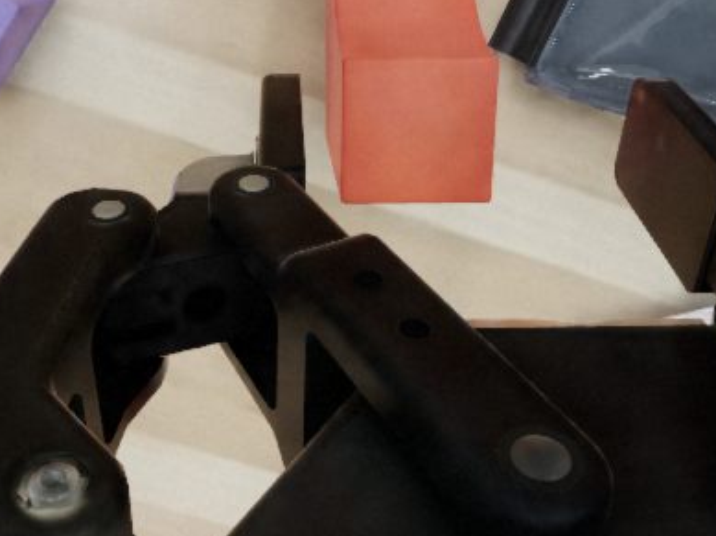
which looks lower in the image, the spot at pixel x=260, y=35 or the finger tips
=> The finger tips are lower in the image.
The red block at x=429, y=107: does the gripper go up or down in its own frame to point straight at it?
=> It's down.
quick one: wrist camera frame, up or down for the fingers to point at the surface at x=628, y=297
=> Shift down.
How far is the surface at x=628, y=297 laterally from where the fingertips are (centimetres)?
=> It's 8.2 cm to the right.
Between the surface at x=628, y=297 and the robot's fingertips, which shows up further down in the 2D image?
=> In the 2D image, the surface at x=628, y=297 appears further down.
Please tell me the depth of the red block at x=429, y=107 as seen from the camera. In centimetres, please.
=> Maybe 20.5 cm.
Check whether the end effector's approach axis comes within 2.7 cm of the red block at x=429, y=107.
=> yep
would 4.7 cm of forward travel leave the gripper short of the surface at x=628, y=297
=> yep
